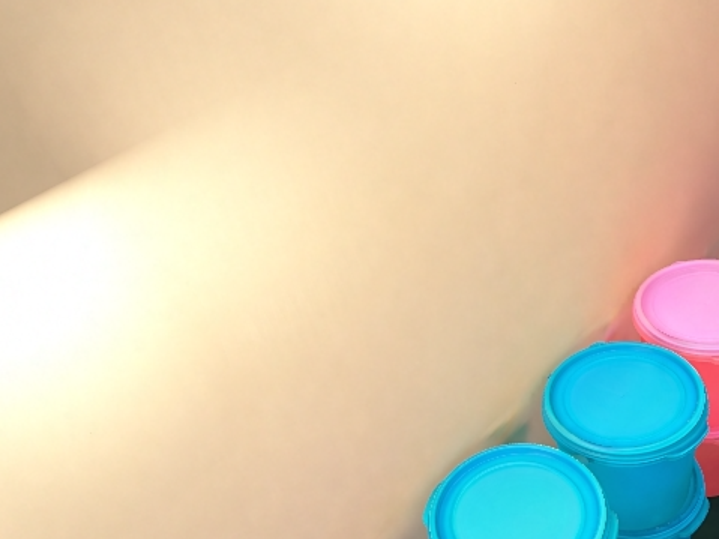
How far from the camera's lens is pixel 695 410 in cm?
81.7

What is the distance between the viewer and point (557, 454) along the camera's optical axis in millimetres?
825

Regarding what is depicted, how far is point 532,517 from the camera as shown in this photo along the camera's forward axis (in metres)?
0.771

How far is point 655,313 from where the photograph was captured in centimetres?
99.6

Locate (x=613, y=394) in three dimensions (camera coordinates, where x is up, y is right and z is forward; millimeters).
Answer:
(-164, 336, 891)

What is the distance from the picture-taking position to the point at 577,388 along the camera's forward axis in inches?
36.17

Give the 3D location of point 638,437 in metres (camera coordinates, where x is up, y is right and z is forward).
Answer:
(-0.206, 0.344, 0.821)

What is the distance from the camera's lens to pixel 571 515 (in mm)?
758

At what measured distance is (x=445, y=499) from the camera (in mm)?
827

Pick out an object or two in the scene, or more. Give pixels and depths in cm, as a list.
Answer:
- blue lid (556, 532): 74.6 cm

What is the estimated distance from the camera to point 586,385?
3.013 ft
